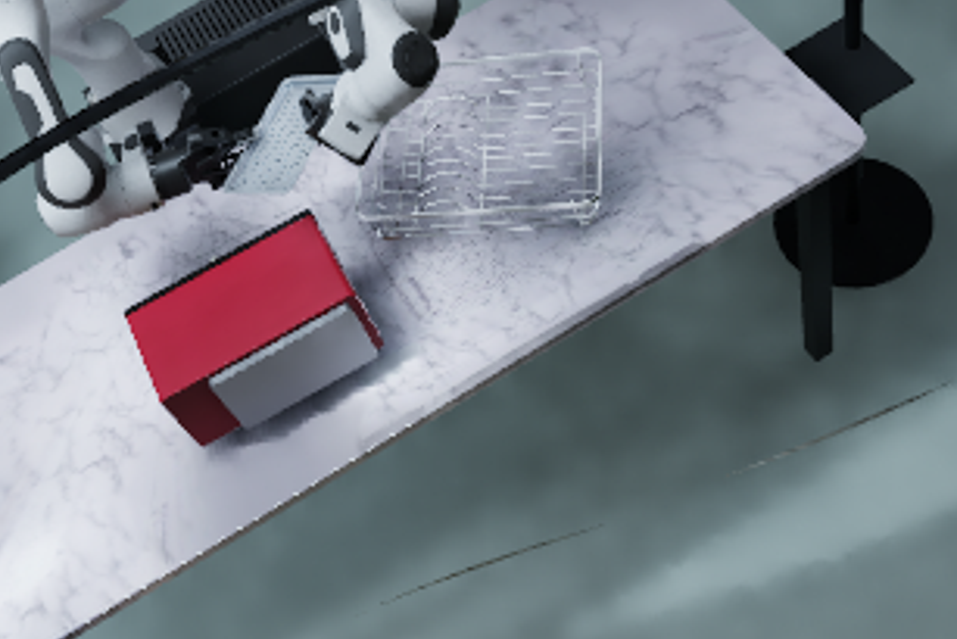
0.44 feet of clearance, enough for the red oven?
Answer: no
Say the depth of the red oven.
Answer: 6.8 feet
